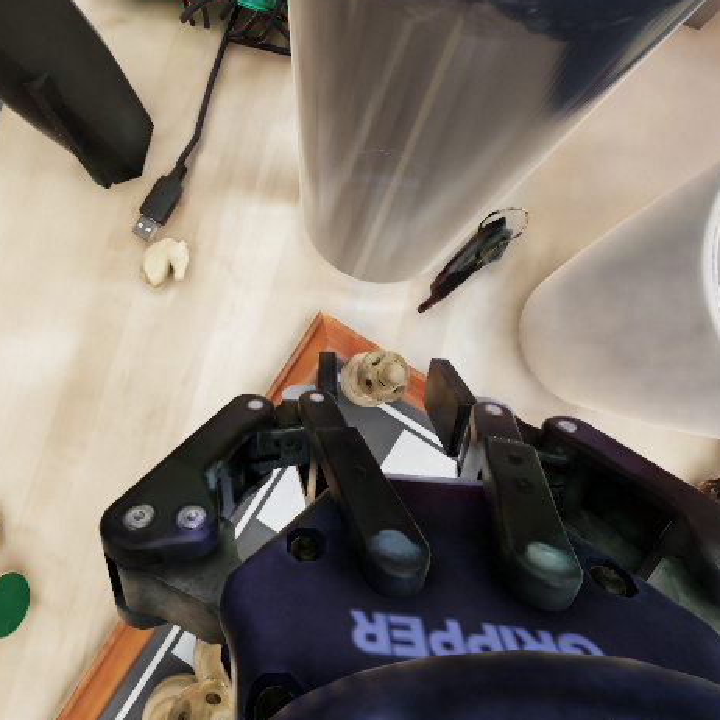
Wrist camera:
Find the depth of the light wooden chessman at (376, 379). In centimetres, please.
15.3
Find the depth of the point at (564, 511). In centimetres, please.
12.7
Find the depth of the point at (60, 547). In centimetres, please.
19.7
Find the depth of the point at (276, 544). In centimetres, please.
7.3
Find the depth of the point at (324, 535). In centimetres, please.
7.7
